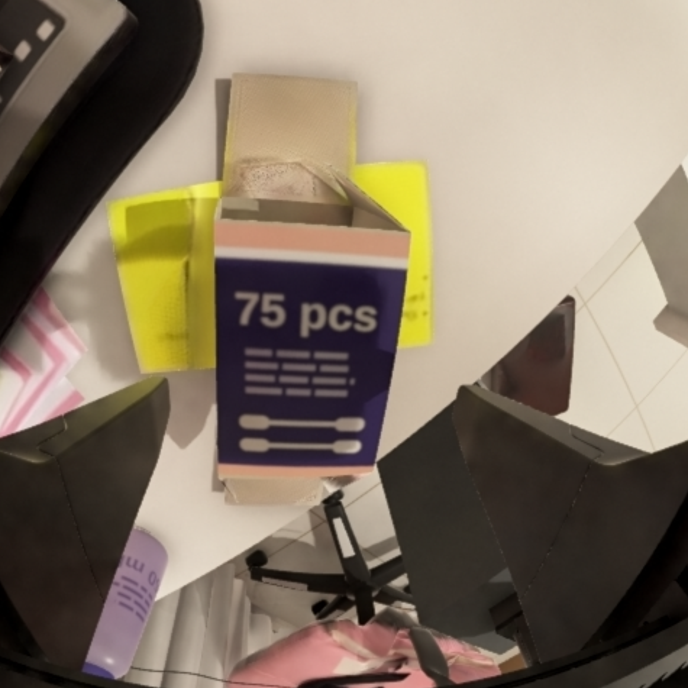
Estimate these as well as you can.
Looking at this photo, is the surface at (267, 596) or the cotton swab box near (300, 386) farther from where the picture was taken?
The surface at (267, 596) is the more distant one.
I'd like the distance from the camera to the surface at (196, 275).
0.165 m from the camera.
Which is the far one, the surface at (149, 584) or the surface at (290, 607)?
The surface at (290, 607) is more distant.
